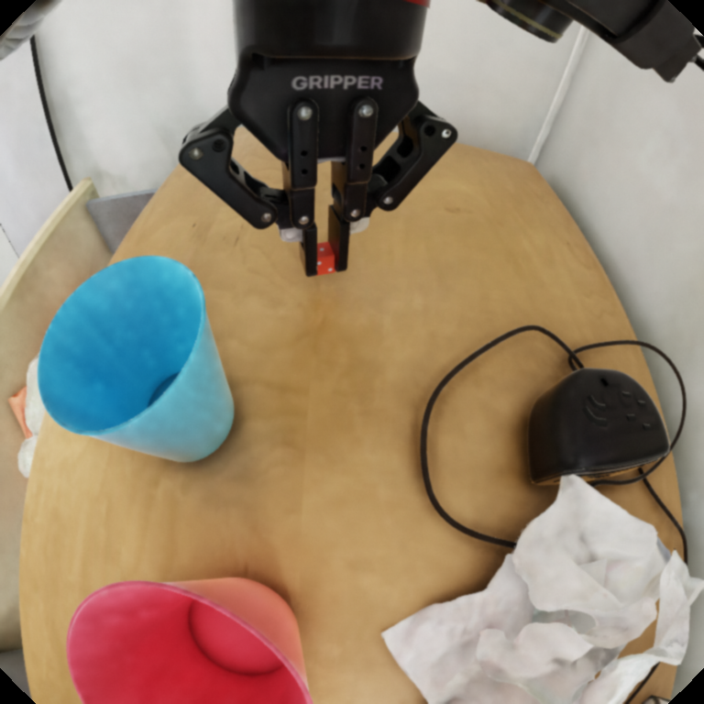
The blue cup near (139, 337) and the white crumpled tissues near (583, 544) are 255 millimetres apart.
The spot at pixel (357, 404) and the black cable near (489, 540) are 102 millimetres apart.
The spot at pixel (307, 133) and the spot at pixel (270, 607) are 180 millimetres apart.
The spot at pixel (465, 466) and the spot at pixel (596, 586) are 97 millimetres apart.
